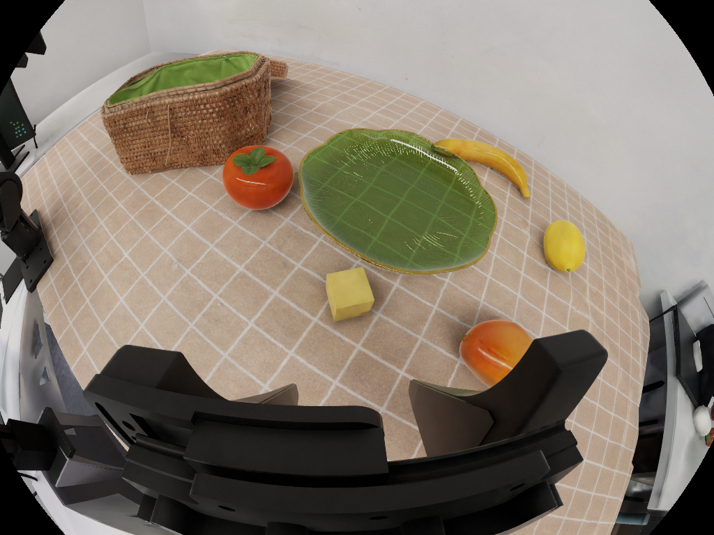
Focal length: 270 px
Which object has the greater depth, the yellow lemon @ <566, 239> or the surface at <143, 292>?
The yellow lemon @ <566, 239> lies farther out.
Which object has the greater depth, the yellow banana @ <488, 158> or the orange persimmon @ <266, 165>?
The yellow banana lies farther out.
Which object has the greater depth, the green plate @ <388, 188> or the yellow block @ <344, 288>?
The green plate lies farther out.
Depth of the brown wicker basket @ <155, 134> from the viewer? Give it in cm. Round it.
Approximately 27 cm.
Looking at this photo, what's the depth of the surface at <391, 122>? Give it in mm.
About 452 mm.
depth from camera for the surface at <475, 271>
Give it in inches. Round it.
Around 12 in.
